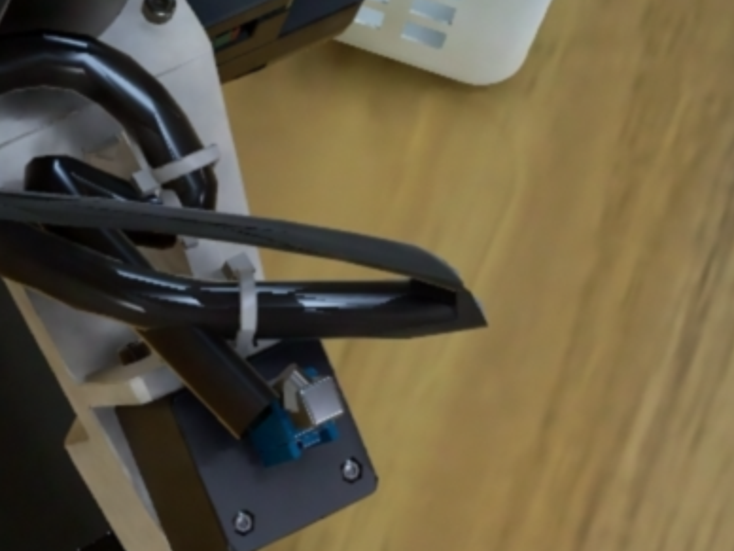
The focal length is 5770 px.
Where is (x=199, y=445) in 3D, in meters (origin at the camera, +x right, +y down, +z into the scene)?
(-0.027, 0.028, 0.933)

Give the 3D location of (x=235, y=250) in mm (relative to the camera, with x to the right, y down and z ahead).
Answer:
(-22, -4, 963)

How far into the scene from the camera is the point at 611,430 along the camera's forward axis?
1.10m

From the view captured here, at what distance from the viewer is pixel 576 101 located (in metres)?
1.13

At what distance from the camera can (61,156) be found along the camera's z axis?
3.054ft

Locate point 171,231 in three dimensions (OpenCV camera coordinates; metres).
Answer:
(-0.030, -0.007, 0.881)

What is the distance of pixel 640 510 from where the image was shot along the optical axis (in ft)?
3.60

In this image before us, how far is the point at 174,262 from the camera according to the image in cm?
93.7

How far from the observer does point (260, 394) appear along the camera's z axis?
91.6 centimetres

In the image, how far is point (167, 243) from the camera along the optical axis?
933 mm

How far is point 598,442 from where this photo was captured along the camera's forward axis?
110.2 centimetres

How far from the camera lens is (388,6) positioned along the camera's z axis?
1101 millimetres
